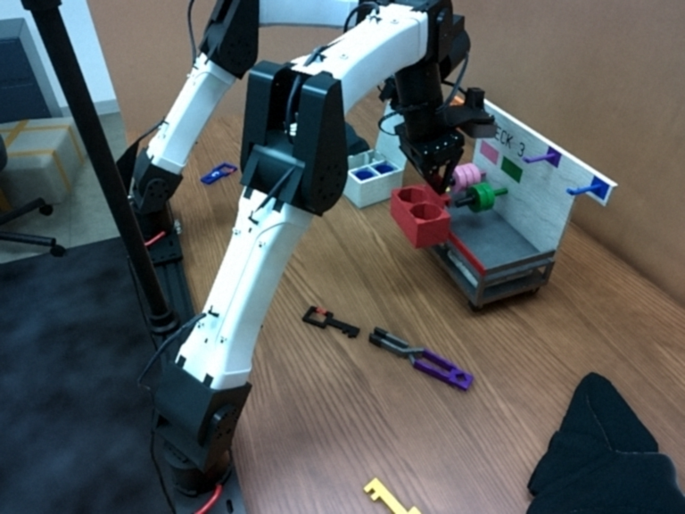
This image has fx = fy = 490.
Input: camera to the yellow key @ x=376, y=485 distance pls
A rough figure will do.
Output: ~22 inches
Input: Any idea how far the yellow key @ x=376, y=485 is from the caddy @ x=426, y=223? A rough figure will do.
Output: ~14 inches
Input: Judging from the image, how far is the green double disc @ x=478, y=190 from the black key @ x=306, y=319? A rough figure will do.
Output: ~14 inches
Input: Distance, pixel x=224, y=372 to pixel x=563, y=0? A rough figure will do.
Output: ~34 inches
